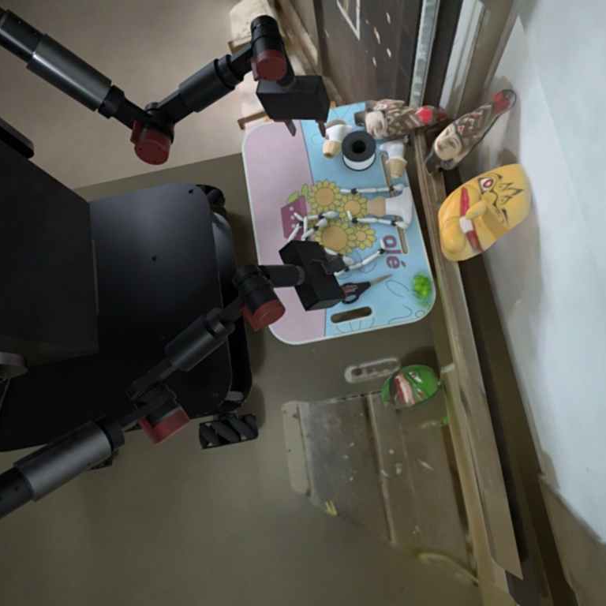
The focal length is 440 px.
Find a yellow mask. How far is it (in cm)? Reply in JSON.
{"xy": [505, 188], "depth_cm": 87.3}
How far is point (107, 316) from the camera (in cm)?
100.4
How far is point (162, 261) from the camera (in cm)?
102.1
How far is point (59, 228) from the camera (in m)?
0.736
